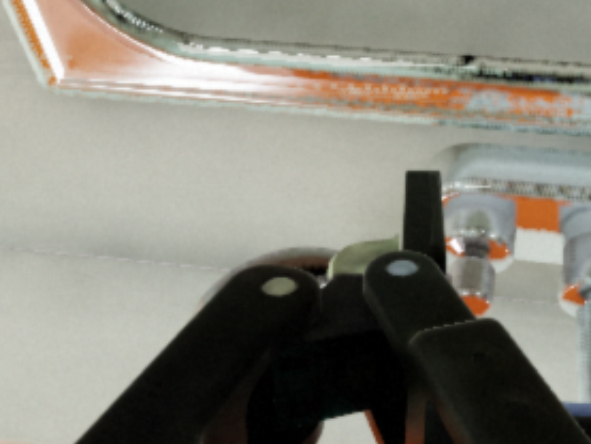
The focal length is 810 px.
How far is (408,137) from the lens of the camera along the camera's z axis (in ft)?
1.119

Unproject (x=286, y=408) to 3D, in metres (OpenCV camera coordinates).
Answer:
(-0.001, 0.027, 0.122)

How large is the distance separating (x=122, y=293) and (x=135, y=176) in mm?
79

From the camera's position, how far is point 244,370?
10.4cm

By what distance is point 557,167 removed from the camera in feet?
1.036

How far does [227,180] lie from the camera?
39.2 cm

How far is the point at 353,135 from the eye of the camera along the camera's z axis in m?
0.348

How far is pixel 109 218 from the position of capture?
1.441 feet

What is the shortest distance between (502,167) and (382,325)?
0.219 meters

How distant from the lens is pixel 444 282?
0.118 metres

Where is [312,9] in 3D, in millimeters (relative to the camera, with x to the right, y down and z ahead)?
(8, -90, 335)

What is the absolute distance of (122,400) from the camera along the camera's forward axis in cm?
9.9

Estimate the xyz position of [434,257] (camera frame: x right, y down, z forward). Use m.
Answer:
(0.023, 0.005, 0.131)

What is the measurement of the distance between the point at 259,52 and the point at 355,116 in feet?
0.156

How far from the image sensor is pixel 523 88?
302 millimetres
